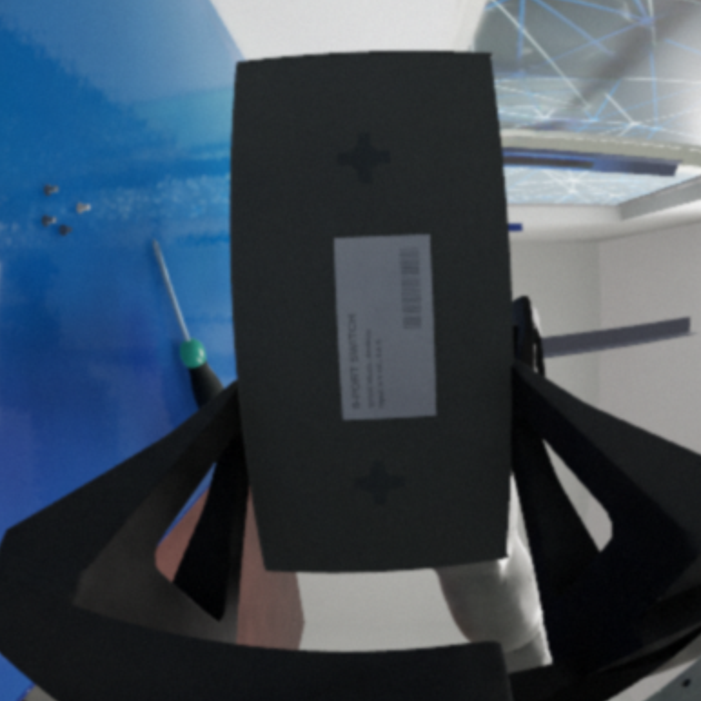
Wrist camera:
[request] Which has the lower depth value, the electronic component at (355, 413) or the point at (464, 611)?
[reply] Between the electronic component at (355, 413) and the point at (464, 611), the one more in the foreground is the electronic component at (355, 413).
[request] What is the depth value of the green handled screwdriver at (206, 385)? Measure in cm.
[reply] The distance from the camera to the green handled screwdriver at (206, 385) comes out to 29.3 cm.
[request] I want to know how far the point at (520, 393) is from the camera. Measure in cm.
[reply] The image puts the point at (520, 393) at a depth of 9.7 cm.
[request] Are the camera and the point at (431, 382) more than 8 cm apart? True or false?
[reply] True.
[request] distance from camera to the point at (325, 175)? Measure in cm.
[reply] The depth of the point at (325, 175) is 9.8 cm.
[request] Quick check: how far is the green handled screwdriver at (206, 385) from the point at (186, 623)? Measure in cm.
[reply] The estimated distance from the point at (186, 623) to the green handled screwdriver at (206, 385) is 23.4 cm.
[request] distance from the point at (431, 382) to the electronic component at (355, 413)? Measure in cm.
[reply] From the point at (431, 382) to the electronic component at (355, 413) it is 2.0 cm.
